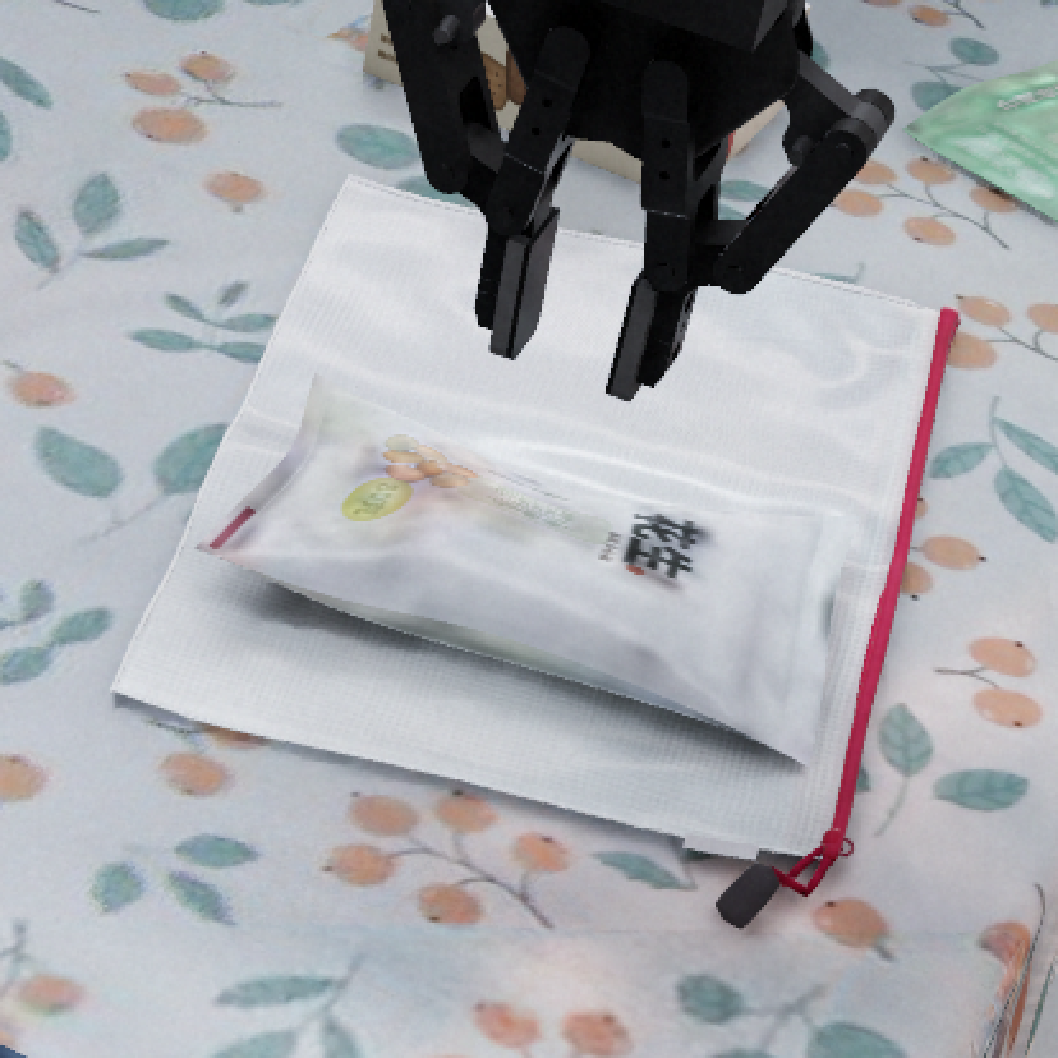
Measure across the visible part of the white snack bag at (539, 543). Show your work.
Real span: about 19.3 cm
Edges: (284, 459), (827, 639)
Span in the image = sqrt((827 - 284)^2 + (639 - 459)^2) = 572 px
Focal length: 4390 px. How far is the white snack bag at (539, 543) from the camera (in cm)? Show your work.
Depth = focal length * real span / span in the image = 4390 * 19.3 / 572 = 148.1 cm
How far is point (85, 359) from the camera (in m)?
1.578
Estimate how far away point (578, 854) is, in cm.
140.6
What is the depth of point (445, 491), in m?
1.469
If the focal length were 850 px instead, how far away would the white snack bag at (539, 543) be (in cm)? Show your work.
Depth = focal length * real span / span in the image = 850 * 19.3 / 572 = 28.7 cm
